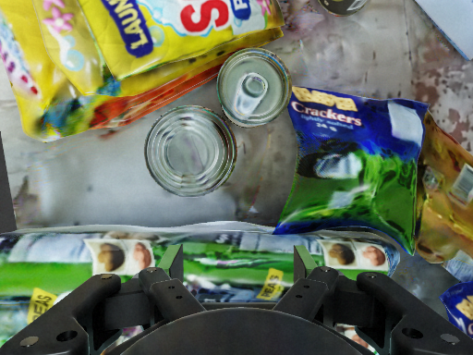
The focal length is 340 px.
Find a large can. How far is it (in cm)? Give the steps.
Location: (194, 160)
Opposite edges: (144, 151), (237, 151)
Size in pixels = 237 - 144 = 93 px
Actual size ≈ 7.3 cm
Depth = focal length · actual size / size in pixels = 340 · 7.3 / 93 = 26.7 cm
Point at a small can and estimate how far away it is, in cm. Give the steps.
Location: (252, 87)
Opposite edges: (254, 48), (254, 127)
Size in pixels = 127 - 48 = 79 px
Actual size ≈ 5.7 cm
Depth = focal length · actual size / size in pixels = 340 · 5.7 / 79 = 24.5 cm
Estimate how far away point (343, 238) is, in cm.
27.5
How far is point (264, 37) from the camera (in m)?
0.284
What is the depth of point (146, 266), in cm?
25.4
